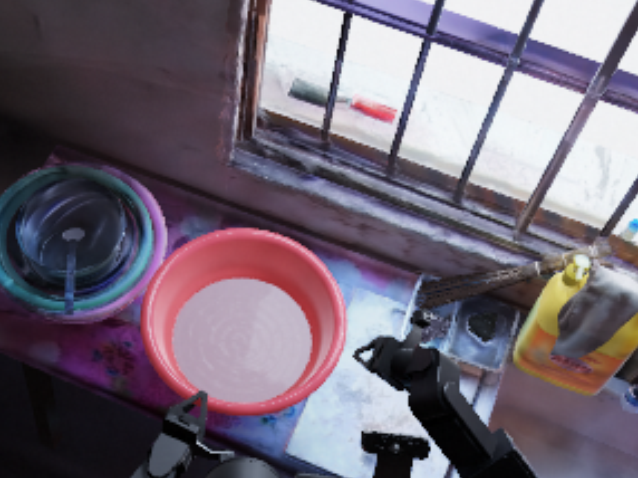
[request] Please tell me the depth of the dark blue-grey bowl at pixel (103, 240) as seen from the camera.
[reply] 2.39 metres
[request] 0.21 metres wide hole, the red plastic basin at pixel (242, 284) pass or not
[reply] No
